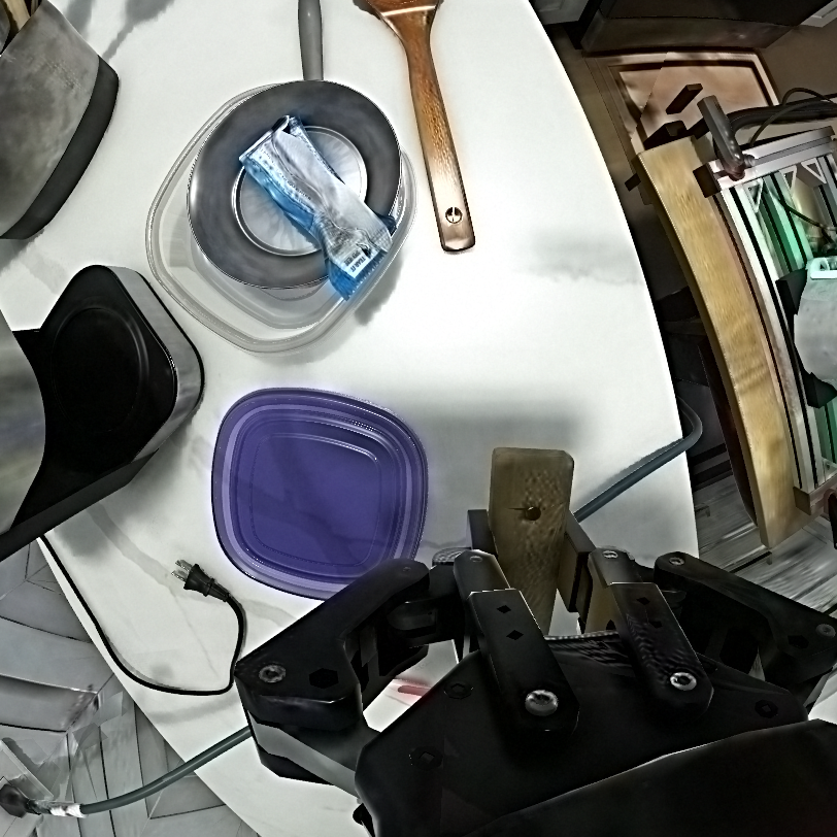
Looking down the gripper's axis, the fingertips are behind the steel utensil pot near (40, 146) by 9.9 cm.
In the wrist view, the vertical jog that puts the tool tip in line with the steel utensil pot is 23.7 cm up.
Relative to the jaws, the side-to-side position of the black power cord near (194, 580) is 24.0 cm left.
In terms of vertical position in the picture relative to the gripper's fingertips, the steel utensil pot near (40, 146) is further up.
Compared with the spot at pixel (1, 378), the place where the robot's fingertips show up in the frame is lower.
